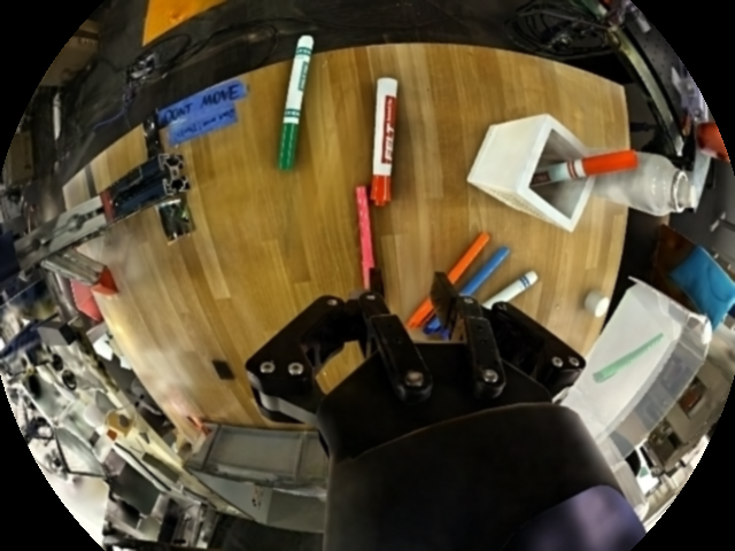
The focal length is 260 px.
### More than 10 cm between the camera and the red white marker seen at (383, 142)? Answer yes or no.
yes

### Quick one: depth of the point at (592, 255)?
~27.1 cm

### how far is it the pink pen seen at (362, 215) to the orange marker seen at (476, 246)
~12.2 cm

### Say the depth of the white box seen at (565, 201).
~16.8 cm

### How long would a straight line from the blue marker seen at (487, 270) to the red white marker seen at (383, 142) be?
~17.2 cm

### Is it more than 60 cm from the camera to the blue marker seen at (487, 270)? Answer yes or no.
no

